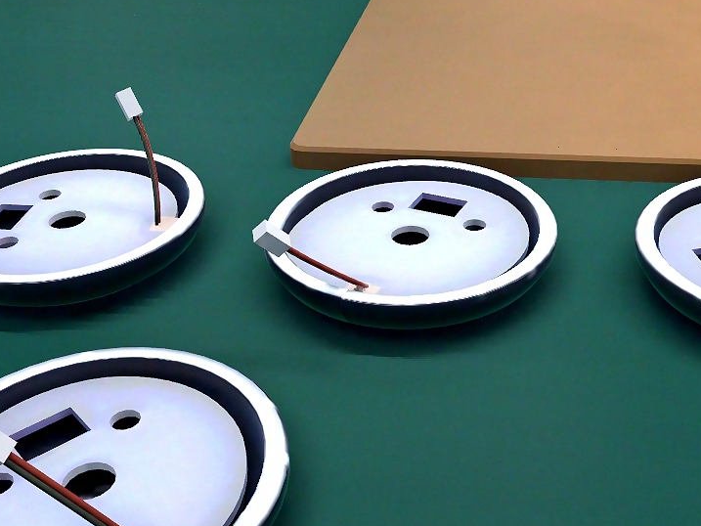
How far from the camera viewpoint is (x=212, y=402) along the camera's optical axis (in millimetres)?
186

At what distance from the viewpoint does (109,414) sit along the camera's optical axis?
18.5cm

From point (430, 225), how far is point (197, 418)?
0.262 feet

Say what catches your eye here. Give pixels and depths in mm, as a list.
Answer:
- wired disc (160, 509): 164 mm

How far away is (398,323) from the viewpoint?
0.679 ft

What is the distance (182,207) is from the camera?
0.26 meters

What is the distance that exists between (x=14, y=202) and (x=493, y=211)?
12.0cm

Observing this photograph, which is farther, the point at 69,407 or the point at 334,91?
the point at 334,91

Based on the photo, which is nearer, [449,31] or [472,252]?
[472,252]

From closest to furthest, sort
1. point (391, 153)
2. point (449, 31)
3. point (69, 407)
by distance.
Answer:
point (69, 407), point (391, 153), point (449, 31)

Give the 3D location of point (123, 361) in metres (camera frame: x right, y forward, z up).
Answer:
(-0.043, 0.195, -0.019)

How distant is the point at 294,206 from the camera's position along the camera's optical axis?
0.24 metres

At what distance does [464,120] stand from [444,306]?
102 mm

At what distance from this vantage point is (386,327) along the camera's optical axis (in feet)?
0.69

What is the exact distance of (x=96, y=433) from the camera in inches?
7.13

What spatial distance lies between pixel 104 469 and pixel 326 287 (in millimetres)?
59

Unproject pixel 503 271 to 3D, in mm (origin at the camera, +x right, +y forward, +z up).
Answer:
(33, 218, -2)

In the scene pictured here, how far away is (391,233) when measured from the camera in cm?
23.5
